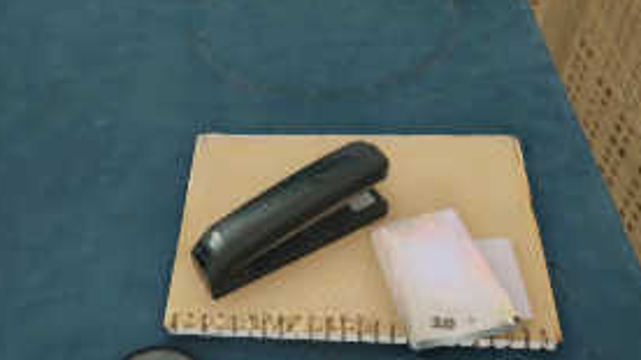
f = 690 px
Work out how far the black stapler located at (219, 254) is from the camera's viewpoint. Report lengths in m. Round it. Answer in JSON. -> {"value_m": 0.37}
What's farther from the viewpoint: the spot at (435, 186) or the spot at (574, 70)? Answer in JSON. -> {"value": "spot at (574, 70)"}
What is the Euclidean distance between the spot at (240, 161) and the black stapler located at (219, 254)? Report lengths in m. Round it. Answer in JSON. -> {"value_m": 0.10}
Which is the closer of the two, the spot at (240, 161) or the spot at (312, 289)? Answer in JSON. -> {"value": "spot at (312, 289)"}
